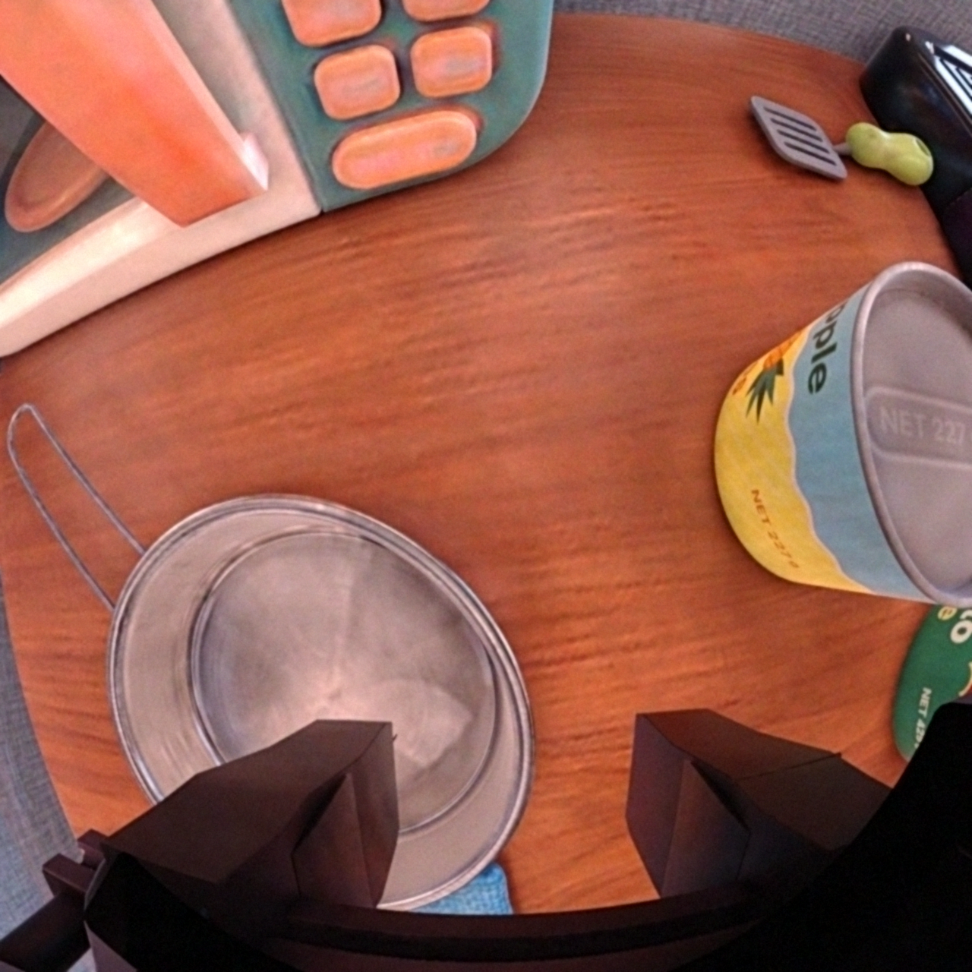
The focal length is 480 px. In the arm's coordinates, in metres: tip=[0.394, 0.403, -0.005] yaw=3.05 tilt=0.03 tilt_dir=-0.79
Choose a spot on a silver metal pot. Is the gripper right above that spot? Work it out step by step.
Silver metal pot: at (234, 664)
Spot straight below the gripper: (511, 731)
Error right in the image ≈ -0.072 m
Error up in the image ≈ 0.002 m
Image right, in the arm's axes = (cos(yaw), sin(yaw)) = (cos(3.05), sin(3.05)) = (-0.996, 0.091)
Image up, in the arm's axes = (-sin(yaw), cos(yaw)) = (-0.091, -0.996)
Move = error right · image right + error up · image up = -0.072 · (-0.996, 0.091) + 0.002 · (-0.091, -0.996) = (0.072, -0.009) m
New position = tip + move = (0.394, 0.403) + (0.072, -0.009) = (0.466, 0.394) m
Distance to move = √(0.072² + (-0.009)²) = 0.073 m
Lined up (within 0.02 m)? 0.073 ≥ 0.02, so no
